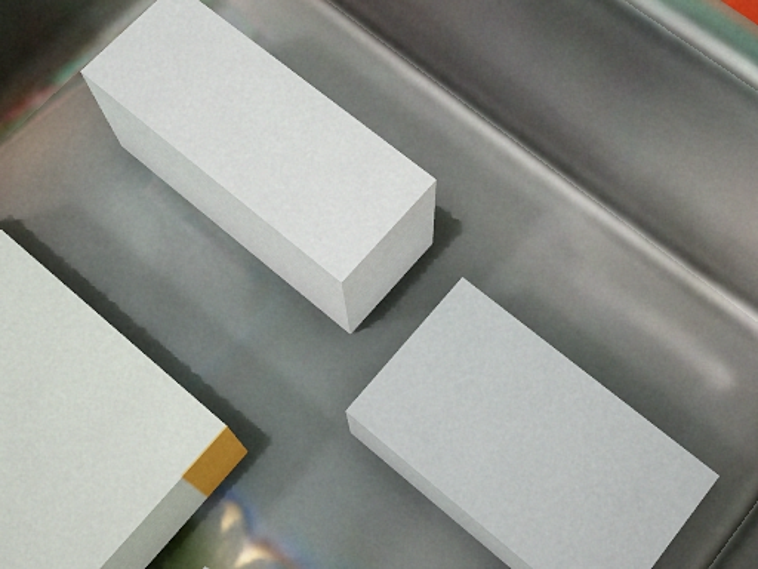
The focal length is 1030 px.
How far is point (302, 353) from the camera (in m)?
0.288
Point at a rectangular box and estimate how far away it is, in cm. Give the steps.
Location: (188, 82)
Opposite edges: (121, 33), (408, 269)
Apparent span = √((408 - 121)² + (269 - 33)²) = 372 px
Real span ≈ 10.0 cm
Depth = focal length × real span / apparent span = 1030 × 10.0 / 372 = 27.7 cm
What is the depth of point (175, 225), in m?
0.302
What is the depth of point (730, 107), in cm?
25.5
